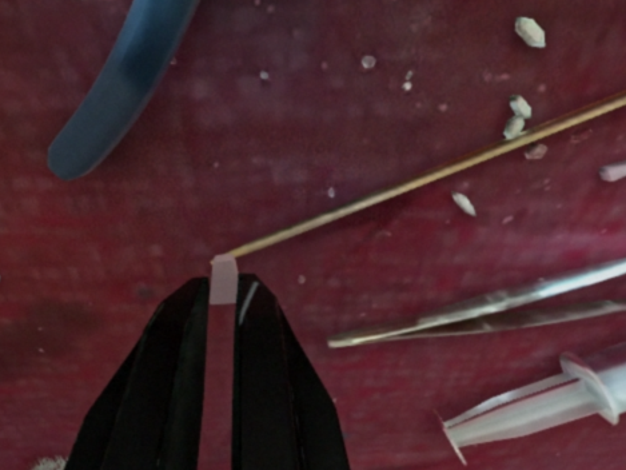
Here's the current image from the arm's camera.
[request] delta depth the metal tweezers at pixel 505,298 vs the pliers at pixel 87,146?
a: 22.2 cm
b: 3.8 cm
c: 12.3 cm
d: 6.8 cm
[reply] d
[request] Estimate the distance from the camera to the spot at pixel 623,362.
a: 24.0 cm
b: 15.8 cm
[reply] b
[request] Tell me the distance from the viewpoint to the spot at pixel 134,387.
a: 6.2 cm
b: 4.1 cm
[reply] b
[request] The spot at pixel 465,162 and the spot at pixel 491,429: which one is nearer to the camera?
a: the spot at pixel 491,429
b: the spot at pixel 465,162
[reply] b
[request] How much depth separates the spot at pixel 135,31 from the spot at pixel 518,394?
a: 10.5 cm
b: 22.8 cm
[reply] a
